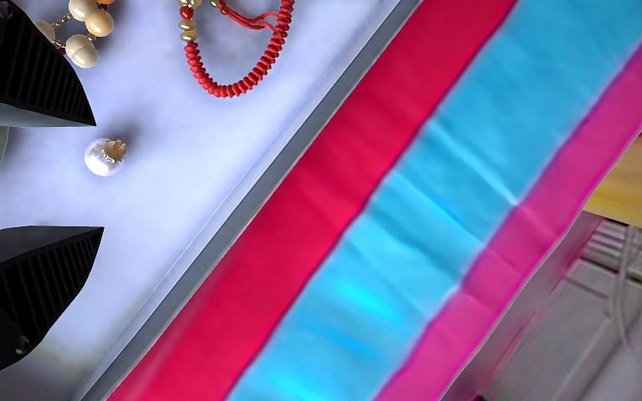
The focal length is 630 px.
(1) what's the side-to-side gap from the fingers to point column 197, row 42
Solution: Right by 1.8cm.
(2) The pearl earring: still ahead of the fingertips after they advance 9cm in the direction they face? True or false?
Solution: False.
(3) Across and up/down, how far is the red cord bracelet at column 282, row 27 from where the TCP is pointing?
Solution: Right by 5.4cm and up by 5.4cm.
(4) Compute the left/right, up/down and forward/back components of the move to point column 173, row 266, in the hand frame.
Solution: Right by 0.4cm, down by 3.9cm and forward by 8.1cm.
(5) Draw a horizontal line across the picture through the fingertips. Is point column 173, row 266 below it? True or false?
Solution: True.
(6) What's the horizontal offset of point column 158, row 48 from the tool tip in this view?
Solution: Right by 0.5cm.
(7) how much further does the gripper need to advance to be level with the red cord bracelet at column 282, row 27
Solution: Around 6.0cm.
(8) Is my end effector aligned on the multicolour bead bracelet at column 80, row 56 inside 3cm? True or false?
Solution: False.
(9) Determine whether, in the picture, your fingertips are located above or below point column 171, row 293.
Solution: Above.
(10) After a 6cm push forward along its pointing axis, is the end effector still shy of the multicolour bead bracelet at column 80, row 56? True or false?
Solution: False.
